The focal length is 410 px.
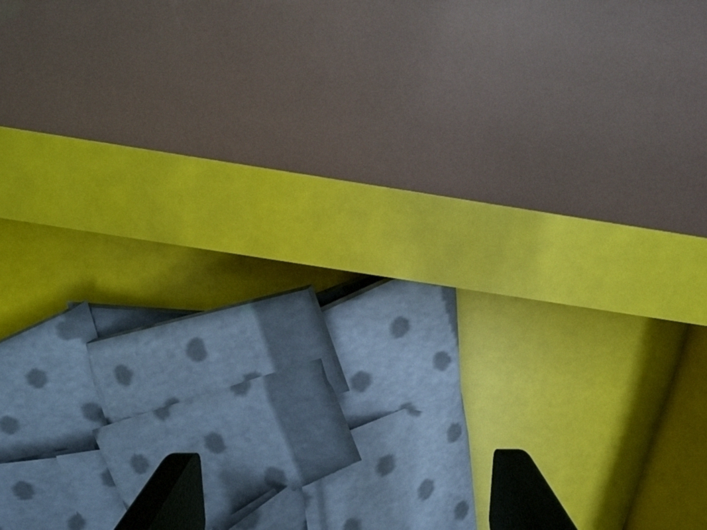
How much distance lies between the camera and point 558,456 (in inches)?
7.26

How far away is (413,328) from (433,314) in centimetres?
1.0

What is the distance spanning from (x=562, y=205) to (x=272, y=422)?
0.142m

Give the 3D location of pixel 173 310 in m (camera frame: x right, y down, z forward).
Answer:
(-0.074, 0.019, 0.168)

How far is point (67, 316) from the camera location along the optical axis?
0.162m

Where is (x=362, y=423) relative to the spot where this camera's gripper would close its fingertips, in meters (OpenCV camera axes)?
(0.005, 0.014, 0.066)

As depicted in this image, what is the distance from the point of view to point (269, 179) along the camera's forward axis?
99 millimetres

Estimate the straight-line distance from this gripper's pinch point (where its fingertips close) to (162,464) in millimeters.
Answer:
39

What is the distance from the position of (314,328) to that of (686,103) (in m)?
0.169

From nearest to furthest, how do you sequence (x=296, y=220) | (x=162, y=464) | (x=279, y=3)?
(x=162, y=464) < (x=296, y=220) < (x=279, y=3)

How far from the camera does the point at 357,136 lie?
0.535ft

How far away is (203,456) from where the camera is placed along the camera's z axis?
5.93 inches

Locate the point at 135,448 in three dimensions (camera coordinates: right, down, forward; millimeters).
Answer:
(-84, 71, 158)

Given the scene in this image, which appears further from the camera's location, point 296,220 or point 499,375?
point 499,375

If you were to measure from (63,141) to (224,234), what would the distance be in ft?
0.143

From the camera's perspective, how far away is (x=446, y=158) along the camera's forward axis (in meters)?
0.164

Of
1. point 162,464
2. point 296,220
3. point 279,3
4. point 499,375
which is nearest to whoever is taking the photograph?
point 162,464

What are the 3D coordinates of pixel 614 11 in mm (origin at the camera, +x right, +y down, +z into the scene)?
(99, -96, 153)

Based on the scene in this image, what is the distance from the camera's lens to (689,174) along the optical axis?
0.538ft

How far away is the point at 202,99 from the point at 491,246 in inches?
5.02

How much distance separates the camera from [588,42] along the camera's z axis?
155 millimetres

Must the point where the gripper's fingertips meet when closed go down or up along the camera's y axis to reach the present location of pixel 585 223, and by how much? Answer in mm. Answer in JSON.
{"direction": "up", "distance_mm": 58}

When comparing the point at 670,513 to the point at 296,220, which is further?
the point at 670,513

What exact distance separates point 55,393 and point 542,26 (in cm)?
24.2

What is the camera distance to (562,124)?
16.1 centimetres

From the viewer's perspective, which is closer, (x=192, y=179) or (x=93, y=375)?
(x=192, y=179)

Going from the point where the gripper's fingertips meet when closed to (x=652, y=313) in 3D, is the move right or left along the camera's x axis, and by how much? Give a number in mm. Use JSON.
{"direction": "right", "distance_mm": 78}
